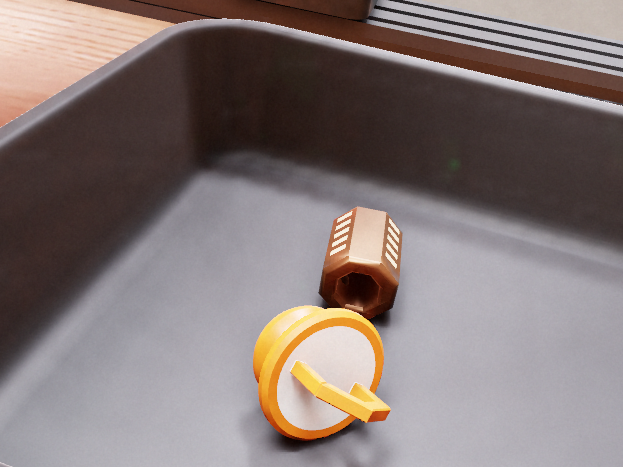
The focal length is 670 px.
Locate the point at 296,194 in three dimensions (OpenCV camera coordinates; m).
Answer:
(-0.005, -0.013, 0.228)

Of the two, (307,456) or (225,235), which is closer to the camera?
(307,456)

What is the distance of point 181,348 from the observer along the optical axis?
6.48 inches

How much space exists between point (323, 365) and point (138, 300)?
6.0cm

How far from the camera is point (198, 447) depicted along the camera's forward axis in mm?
142

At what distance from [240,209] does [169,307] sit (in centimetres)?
5.1

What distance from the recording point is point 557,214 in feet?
0.734

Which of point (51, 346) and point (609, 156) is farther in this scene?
point (609, 156)

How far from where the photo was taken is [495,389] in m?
0.167

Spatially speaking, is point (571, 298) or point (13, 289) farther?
point (571, 298)

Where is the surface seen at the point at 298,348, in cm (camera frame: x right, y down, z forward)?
(-0.3, 2.3, 13.6)

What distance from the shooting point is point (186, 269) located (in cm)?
18.9

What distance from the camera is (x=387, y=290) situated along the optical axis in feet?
0.568

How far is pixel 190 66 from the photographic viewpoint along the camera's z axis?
0.727ft

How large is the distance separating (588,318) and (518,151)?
5.9 cm

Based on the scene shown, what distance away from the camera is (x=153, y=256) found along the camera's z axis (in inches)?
7.55

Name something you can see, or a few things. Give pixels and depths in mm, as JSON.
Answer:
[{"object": "round stopper", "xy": [312, 353], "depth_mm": 139}, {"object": "brown hollow cylinder", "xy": [359, 235], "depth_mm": 178}]

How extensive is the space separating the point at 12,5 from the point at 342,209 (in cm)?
23.4
